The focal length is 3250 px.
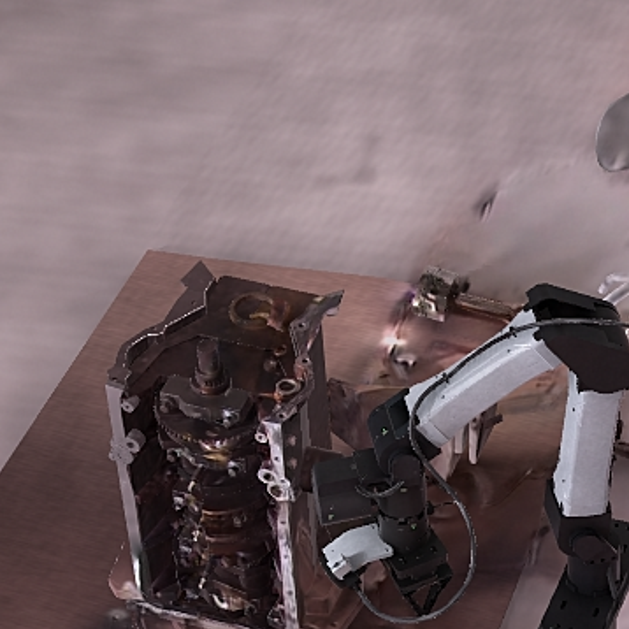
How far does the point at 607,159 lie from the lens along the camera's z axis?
4719 mm

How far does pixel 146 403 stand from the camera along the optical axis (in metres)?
3.879

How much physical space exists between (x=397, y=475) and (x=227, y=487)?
0.287 meters

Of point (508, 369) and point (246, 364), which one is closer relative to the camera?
point (508, 369)

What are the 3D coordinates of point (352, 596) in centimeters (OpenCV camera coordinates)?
(4.7, 34.8, 401.0)

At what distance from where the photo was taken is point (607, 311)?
11.918ft

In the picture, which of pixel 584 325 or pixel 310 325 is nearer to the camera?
pixel 584 325

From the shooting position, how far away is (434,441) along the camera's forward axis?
11.923 feet

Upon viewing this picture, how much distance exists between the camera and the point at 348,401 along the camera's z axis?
4036 mm

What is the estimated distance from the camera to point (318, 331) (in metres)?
3.956

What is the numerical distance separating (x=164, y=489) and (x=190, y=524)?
0.066m

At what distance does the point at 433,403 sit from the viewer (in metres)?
3.616

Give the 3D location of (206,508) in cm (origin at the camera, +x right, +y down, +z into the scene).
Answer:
(-12.9, 23.1, 387.1)

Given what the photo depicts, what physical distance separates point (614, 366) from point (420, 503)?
286 millimetres

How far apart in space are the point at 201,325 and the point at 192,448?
0.170 metres

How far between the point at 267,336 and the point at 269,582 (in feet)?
1.064

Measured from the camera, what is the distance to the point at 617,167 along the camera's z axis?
4708 millimetres

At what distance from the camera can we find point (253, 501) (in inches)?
152.60

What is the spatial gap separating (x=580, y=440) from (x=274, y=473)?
369mm

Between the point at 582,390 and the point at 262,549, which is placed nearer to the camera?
the point at 582,390

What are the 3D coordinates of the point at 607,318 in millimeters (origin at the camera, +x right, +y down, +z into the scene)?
(326, 5, 3621)
